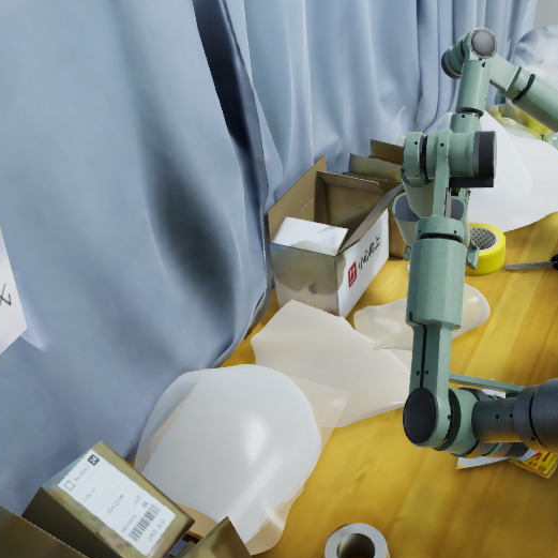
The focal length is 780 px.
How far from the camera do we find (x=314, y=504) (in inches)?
42.19

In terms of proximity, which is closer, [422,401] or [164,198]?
[422,401]

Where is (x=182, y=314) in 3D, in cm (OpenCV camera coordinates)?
(-14.0, 5.1, 113.5)

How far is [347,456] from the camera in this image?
1.132m

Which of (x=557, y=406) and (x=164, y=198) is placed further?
(x=164, y=198)

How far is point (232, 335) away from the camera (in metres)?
1.251

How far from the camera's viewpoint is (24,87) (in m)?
0.755

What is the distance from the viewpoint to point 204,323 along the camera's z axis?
119.3 cm

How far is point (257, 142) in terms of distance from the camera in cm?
110.5

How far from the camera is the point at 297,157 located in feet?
4.488

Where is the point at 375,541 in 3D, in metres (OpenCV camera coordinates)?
(0.117, 0.319, 0.955)

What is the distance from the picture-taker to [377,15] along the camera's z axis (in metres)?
1.530

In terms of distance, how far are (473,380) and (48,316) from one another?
1.585 ft

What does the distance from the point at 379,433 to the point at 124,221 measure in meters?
0.498

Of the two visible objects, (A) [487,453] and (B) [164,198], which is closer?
(A) [487,453]

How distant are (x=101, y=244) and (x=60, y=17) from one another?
265 mm

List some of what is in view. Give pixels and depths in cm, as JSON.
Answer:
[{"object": "open cardboard box", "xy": [326, 253], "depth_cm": 128.5}]

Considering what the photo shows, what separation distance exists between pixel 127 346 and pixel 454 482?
48.2cm
